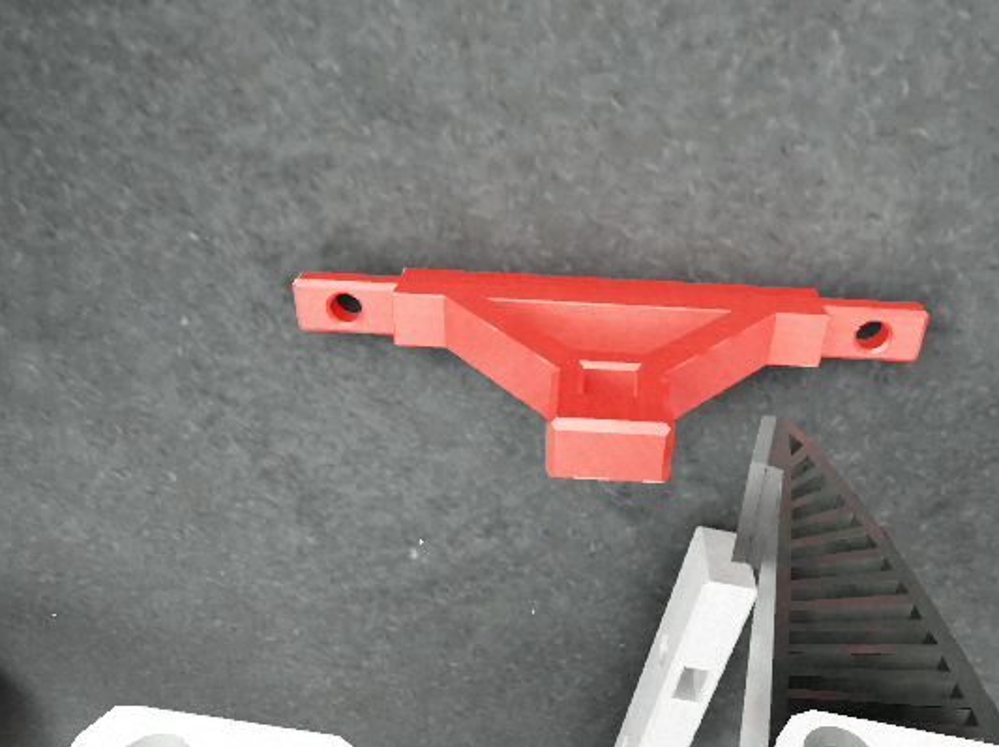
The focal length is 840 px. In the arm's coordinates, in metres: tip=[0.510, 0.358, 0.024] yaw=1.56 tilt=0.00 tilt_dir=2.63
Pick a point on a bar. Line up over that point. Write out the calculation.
Bar: at (698, 643)
Spot straight below the gripper: (638, 423)
Error right in the image: about 0.019 m
Error up in the image: about -0.064 m
Image right, in the arm's axes = (cos(yaw), sin(yaw)) = (cos(1.56), sin(1.56)) = (0.011, 1.000)
Image up, in the arm's axes = (-sin(yaw), cos(yaw)) = (-1.000, 0.011)
Move = error right * image right + error up * image up = 0.019 * (0.011, 1.000) + (-0.064) * (-1.000, 0.011) = (0.064, 0.018) m
Goal = tip + move = (0.510, 0.358) + (0.064, 0.018) = (0.574, 0.376) m
Length of the move = sqrt(0.064^2 + 0.018^2) = 0.066 m
Lined up to begin with (within 0.02 m)? 0.066 >= 0.02, so no
